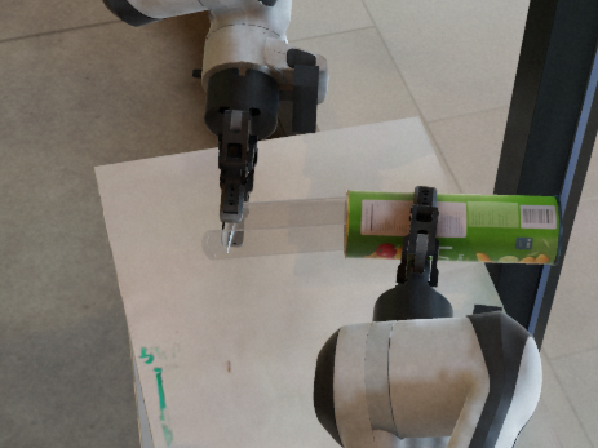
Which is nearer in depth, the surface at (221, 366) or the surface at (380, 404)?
surface at (380, 404)
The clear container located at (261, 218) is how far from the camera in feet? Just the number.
4
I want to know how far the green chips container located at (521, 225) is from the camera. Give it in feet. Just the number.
4
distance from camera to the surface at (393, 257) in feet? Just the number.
4
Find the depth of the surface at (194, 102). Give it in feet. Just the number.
9
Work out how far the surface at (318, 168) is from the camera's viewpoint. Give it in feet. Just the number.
5
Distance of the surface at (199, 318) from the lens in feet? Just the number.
5
